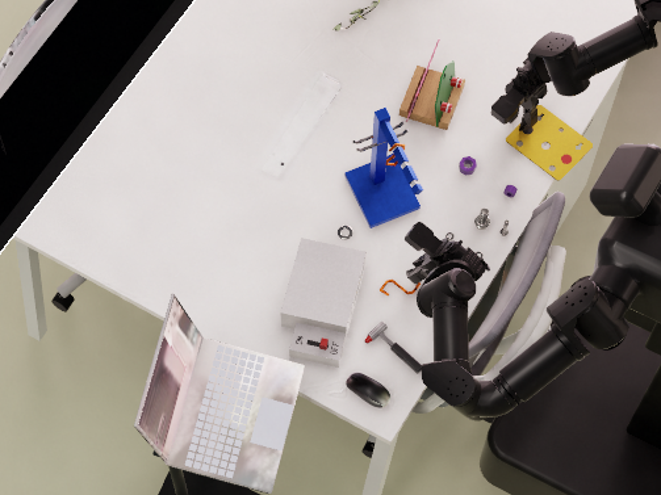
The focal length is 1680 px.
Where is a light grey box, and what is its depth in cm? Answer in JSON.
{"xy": [319, 273], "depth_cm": 390.6}
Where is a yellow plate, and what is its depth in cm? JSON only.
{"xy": [532, 149], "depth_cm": 403.7}
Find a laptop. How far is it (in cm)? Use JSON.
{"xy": [249, 394], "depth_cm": 373.5}
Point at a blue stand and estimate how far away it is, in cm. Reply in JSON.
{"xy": [377, 189], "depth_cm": 402.5}
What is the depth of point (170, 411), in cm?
364.6
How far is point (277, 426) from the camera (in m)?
3.72
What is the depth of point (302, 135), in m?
4.10
